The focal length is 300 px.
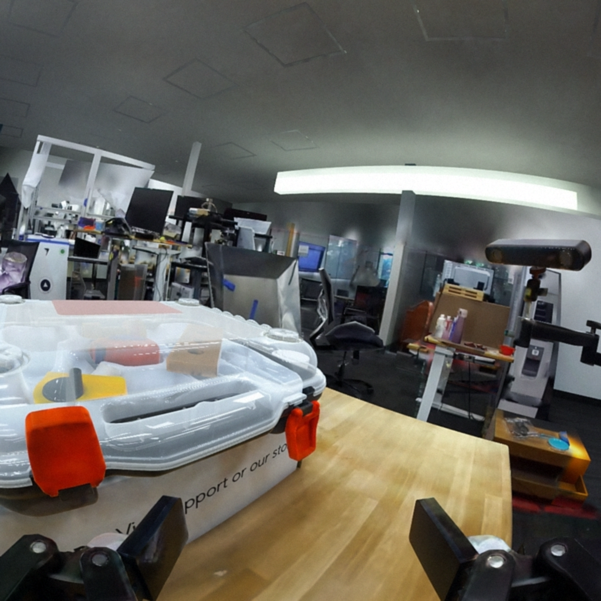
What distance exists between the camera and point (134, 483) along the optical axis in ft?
0.469

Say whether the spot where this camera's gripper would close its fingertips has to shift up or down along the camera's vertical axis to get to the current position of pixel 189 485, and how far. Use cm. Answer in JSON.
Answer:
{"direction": "down", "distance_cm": 5.7}

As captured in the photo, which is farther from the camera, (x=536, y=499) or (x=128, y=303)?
(x=536, y=499)

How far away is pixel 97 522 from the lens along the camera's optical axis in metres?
0.118

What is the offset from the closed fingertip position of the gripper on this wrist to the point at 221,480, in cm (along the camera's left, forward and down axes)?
(6.6, 11.7, 7.1)

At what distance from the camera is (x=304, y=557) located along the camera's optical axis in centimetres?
19.9

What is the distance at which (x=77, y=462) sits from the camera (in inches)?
3.08

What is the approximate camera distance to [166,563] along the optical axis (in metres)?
0.061

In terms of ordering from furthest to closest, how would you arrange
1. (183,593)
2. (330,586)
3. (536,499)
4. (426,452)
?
(536,499) → (426,452) → (330,586) → (183,593)

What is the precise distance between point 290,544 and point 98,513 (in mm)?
179

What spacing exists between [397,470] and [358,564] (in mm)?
182

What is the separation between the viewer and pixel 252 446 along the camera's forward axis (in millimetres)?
245

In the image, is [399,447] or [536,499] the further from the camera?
[536,499]

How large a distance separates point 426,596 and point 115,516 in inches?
10.13

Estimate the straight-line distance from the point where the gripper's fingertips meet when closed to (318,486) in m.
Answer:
0.256

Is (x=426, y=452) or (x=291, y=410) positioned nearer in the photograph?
(x=291, y=410)

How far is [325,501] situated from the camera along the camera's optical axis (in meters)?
0.285

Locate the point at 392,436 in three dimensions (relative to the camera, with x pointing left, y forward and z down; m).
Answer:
(-0.156, 0.454, 0.232)

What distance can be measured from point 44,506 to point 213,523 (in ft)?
0.612

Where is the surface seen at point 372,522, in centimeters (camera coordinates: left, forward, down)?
(-7.8, 25.4, 24.0)

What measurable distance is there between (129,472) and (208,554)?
16.0 centimetres

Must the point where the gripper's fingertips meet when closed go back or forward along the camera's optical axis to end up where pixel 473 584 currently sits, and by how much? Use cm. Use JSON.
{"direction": "back", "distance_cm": 6.2}

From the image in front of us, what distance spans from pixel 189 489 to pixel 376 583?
0.183 metres

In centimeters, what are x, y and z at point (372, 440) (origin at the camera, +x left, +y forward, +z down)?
(-11.8, 43.8, 22.8)

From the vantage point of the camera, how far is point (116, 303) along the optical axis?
0.844 ft

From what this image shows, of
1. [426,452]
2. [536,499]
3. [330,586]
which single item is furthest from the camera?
[536,499]

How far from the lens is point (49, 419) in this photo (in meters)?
0.070
